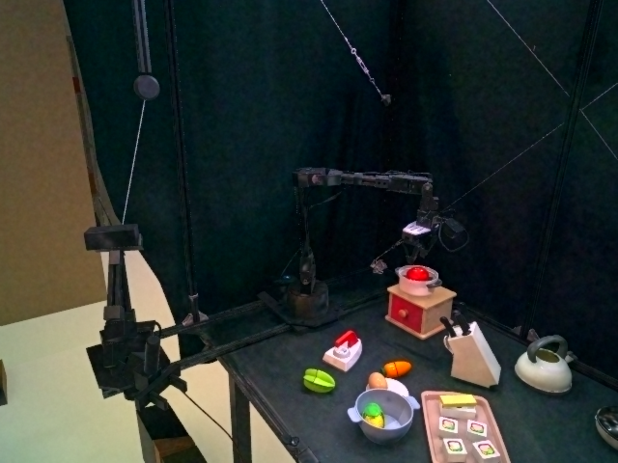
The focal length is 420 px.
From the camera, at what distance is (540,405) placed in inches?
38.04

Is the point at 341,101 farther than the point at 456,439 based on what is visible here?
Yes

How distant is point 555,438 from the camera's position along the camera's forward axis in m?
0.88

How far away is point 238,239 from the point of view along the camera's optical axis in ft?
4.21

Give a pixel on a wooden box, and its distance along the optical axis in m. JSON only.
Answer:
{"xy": [412, 318], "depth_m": 1.231}

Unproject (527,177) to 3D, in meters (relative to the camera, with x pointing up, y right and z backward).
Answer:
(0.146, 0.584, -1.122)

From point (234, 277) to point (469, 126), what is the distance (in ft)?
2.76

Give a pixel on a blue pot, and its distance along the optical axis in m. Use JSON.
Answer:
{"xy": [389, 400], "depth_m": 0.930}

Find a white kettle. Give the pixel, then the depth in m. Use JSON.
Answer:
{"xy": [550, 365], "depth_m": 1.001}

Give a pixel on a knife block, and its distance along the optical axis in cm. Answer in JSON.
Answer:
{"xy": [479, 356], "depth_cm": 100.0}

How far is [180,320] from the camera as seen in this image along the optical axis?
49.38 inches

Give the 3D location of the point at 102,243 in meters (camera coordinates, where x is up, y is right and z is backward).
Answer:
(-0.025, -0.427, -0.870)

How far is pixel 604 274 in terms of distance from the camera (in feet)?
3.32

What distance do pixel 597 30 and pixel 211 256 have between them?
1.10 meters

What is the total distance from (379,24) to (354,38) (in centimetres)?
11.0

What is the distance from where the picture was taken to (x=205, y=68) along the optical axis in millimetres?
1079

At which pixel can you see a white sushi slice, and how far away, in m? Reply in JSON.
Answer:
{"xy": [454, 449], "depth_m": 0.815}

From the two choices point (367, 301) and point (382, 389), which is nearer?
point (382, 389)

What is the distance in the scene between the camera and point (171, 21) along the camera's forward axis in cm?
98.6

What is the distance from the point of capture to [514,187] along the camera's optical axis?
115.8 centimetres

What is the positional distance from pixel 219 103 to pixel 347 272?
2.572 ft
